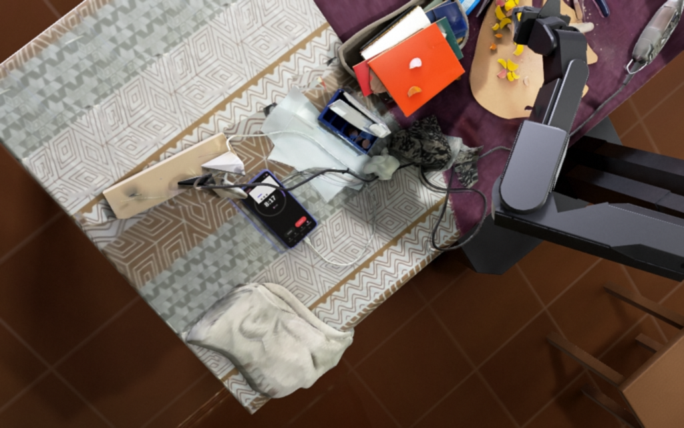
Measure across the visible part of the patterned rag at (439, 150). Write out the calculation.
Physical span: about 9.1 cm
Edge pixels: (426, 172), (449, 135)
Span in pixels = sqrt((449 - 426)^2 + (172 - 135)^2) = 44 px
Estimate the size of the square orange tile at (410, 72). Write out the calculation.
Physical span: about 15.4 cm
Edge pixels: (387, 90), (448, 45)
Span in pixels = sqrt((448 - 387)^2 + (90 - 45)^2) = 76 px
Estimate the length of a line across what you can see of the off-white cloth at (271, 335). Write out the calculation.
Physical span: about 19.5 cm
Edge pixels: (243, 376), (297, 299)
Span in pixels = sqrt((297 - 243)^2 + (376 - 299)^2) = 94 px
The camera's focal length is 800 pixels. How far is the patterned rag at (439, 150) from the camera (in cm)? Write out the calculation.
Depth = focal length * physical span / span in pixels = 800 * 9.1 / 44 = 165.5 cm
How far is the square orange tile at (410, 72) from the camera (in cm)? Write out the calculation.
Depth = focal length * physical span / span in pixels = 800 * 15.4 / 76 = 162.1 cm
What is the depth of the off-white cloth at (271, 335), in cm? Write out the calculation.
Depth = focal length * physical span / span in pixels = 800 * 19.5 / 94 = 166.0 cm
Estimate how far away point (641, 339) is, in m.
2.953
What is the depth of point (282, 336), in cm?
163.2
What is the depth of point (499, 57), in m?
1.681
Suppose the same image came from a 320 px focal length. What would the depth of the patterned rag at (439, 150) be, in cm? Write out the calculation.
Depth = focal length * physical span / span in pixels = 320 * 9.1 / 44 = 66.2 cm
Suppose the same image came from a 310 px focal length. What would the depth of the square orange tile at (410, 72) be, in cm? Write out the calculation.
Depth = focal length * physical span / span in pixels = 310 * 15.4 / 76 = 62.8 cm
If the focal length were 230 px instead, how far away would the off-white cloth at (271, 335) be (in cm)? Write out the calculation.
Depth = focal length * physical span / span in pixels = 230 * 19.5 / 94 = 47.7 cm
